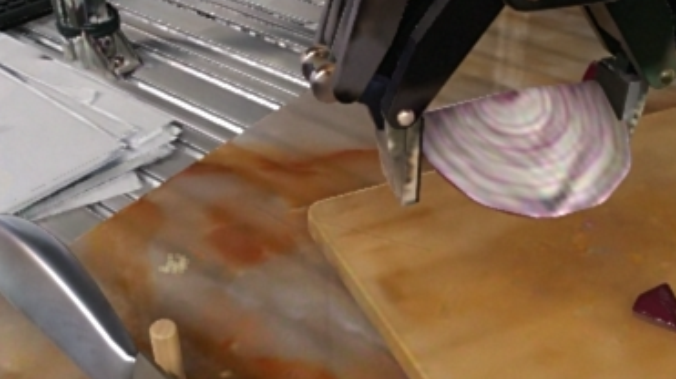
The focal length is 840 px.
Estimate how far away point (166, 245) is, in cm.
48.5
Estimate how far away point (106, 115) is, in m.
0.584
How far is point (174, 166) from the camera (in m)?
0.553
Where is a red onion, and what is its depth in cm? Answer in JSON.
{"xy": [505, 135], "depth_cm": 29.5}
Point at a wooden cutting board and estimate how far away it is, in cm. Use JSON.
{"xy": [545, 361], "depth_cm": 38.9}
